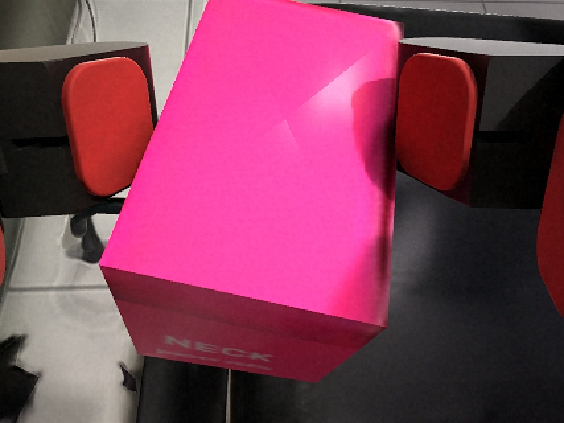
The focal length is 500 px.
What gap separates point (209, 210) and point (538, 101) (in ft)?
0.28

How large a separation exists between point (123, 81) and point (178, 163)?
0.085 feet

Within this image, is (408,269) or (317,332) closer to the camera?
(317,332)

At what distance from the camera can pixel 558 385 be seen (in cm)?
30.1

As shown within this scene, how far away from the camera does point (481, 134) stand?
126mm

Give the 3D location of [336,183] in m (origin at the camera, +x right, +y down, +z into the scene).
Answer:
(0.016, -0.008, 0.143)

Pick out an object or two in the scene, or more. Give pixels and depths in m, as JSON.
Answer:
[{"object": "pink box", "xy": [309, 115], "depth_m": 0.155}]

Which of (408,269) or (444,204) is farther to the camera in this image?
(444,204)

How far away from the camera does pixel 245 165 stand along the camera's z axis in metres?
0.14

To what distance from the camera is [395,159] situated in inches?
5.93

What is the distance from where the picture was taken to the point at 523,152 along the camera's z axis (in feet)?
0.39

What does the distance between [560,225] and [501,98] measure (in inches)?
1.70

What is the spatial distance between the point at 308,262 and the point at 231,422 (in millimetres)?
215

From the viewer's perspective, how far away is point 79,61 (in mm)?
122

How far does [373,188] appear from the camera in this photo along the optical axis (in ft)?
0.47

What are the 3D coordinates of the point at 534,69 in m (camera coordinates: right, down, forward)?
(0.058, -0.032, 0.111)

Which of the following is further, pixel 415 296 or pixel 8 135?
pixel 415 296

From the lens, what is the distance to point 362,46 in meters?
0.18
